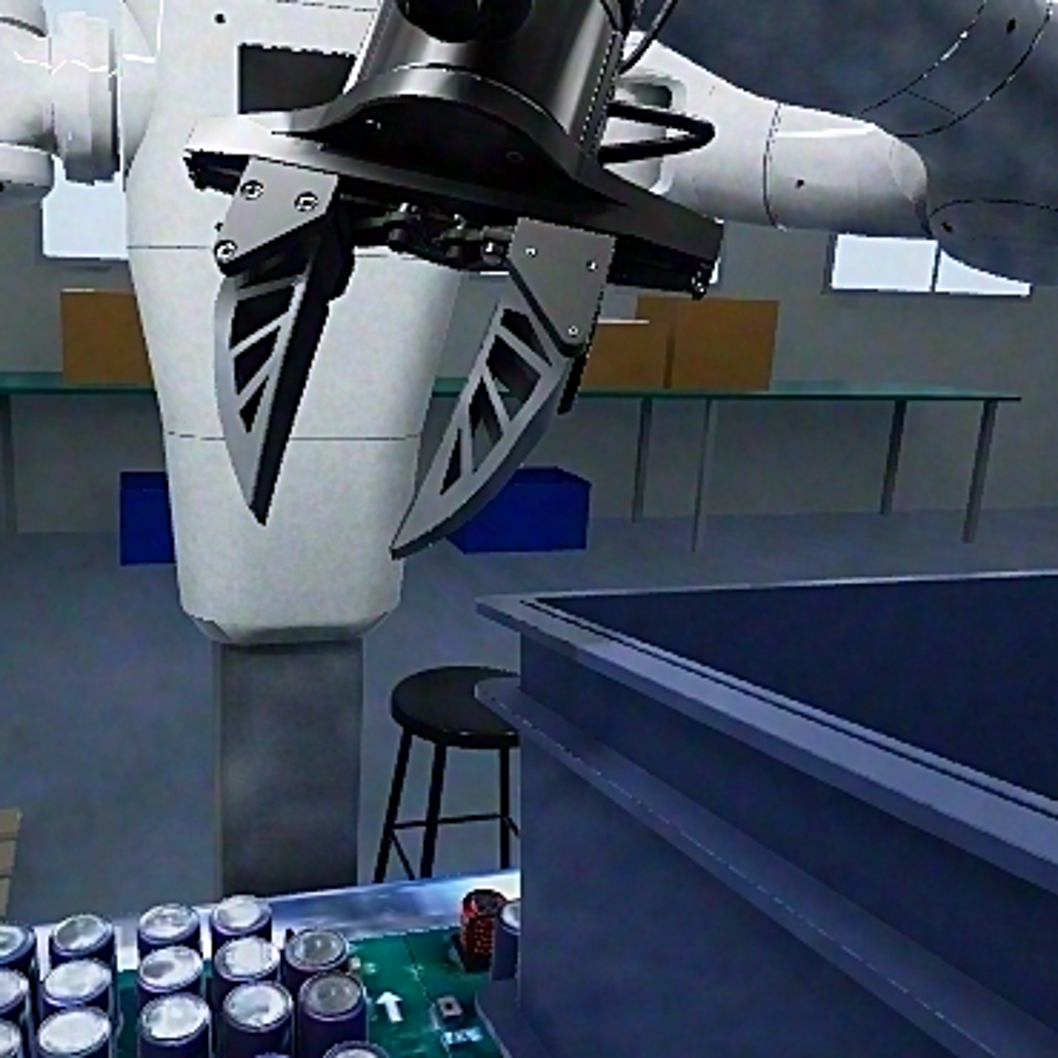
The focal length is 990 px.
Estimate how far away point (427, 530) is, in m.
0.240
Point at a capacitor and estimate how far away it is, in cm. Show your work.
Pixel: (167, 970)
Opposite edges: (134, 986), (202, 968)
Size in the image = √((202 - 134)² + (986 - 968)²) = 70 px
True size ≈ 3.5 cm
Distance from the camera = focal length × true size / size in the image = 990 × 3.5 / 70 = 49.5 cm
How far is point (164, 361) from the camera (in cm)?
60.2
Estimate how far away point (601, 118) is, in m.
0.271
